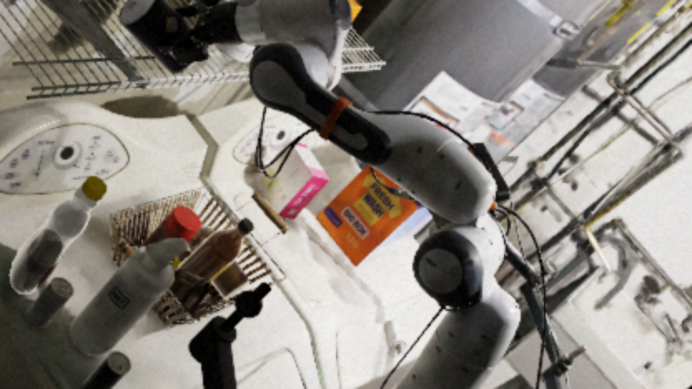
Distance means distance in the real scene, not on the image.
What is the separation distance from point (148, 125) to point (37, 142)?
1.282ft

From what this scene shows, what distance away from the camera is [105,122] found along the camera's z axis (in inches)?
71.32

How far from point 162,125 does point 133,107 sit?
488 millimetres

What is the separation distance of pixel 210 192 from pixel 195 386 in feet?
1.888

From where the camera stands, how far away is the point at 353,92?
2.848 meters

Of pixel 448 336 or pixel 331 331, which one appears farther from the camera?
pixel 331 331

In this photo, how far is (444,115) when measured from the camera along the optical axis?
281.2 cm

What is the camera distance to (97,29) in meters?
1.700

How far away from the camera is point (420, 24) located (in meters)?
2.739

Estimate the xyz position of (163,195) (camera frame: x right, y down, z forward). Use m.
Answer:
(-0.387, 0.001, 2.021)

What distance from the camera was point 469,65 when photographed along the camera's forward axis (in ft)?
8.923

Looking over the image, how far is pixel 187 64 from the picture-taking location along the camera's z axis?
1.699 metres

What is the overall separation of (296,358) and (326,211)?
0.471m

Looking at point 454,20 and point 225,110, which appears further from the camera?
point 454,20

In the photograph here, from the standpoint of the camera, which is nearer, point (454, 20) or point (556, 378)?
point (556, 378)

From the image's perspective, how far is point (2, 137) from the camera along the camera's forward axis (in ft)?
5.286

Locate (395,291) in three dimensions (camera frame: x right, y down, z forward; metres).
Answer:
(0.121, 0.242, 2.396)
